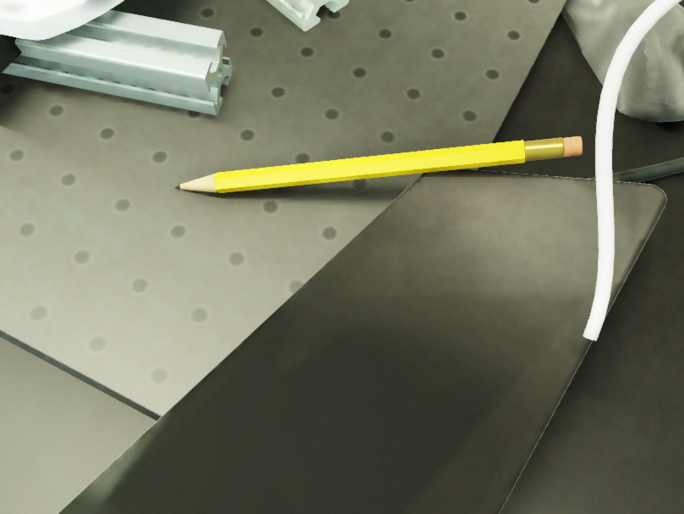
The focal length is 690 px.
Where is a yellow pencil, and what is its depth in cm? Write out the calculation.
Pixel: (571, 146)
Endpoints: (174, 186), (582, 145)
Size in the image = sqrt((582 - 174)^2 + (186 - 145)^2) = 410 px
Physical size ≈ 14.9 cm
Distance from the camera = focal length * physical size / size in the image = 690 * 14.9 / 410 = 25.1 cm
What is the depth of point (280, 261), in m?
0.255
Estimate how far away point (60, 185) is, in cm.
26.9
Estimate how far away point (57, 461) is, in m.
0.235
